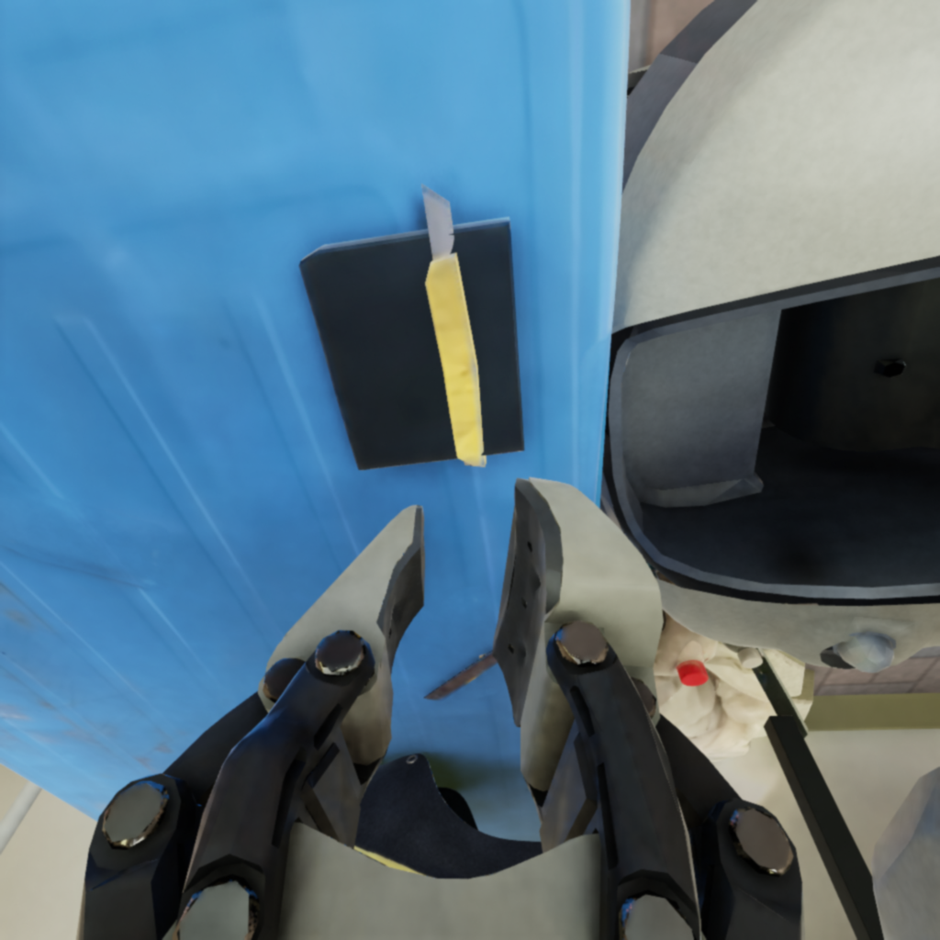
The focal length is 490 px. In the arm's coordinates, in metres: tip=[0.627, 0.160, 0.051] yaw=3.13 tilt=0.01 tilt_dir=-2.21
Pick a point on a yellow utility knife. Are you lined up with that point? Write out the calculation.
Yellow utility knife: at (455, 346)
Spot straight below the gripper: (466, 457)
Error right in the picture ≈ -0.003 m
Error up in the picture ≈ 0.036 m
Picture right, in the arm's axes = (cos(yaw), sin(yaw)) = (cos(3.13), sin(3.13)) = (-1.000, 0.012)
Picture up, in the arm's axes = (-sin(yaw), cos(yaw)) = (-0.012, -1.000)
Move = error right × picture right + error up × picture up = -0.003 × (-1.000, 0.012) + 0.036 × (-0.012, -1.000) = (0.003, -0.036) m
Target = tip + move = (0.627, 0.160) + (0.003, -0.036) = (0.630, 0.124) m
Distance to move = √(0.003² + (-0.036)²) = 0.036 m
Lined up (within 0.02 m)? 0.036 ≥ 0.02, so no
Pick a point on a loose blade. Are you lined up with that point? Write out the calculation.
Loose blade: at (465, 673)
Spot straight below the gripper: (466, 457)
Error right in the picture ≈ 0.002 m
Error up in the picture ≈ -0.137 m
Picture right, in the arm's axes = (cos(yaw), sin(yaw)) = (cos(3.13), sin(3.13)) = (-1.000, 0.012)
Picture up, in the arm's axes = (-sin(yaw), cos(yaw)) = (-0.012, -1.000)
Move = error right × picture right + error up × picture up = 0.002 × (-1.000, 0.012) + (-0.137) × (-0.012, -1.000) = (0.000, 0.137) m
Target = tip + move = (0.627, 0.160) + (0.000, 0.137) = (0.627, 0.297) m
Distance to move = √(0.000² + 0.137²) = 0.137 m
Lined up (within 0.02 m)? 0.137 ≥ 0.02, so no
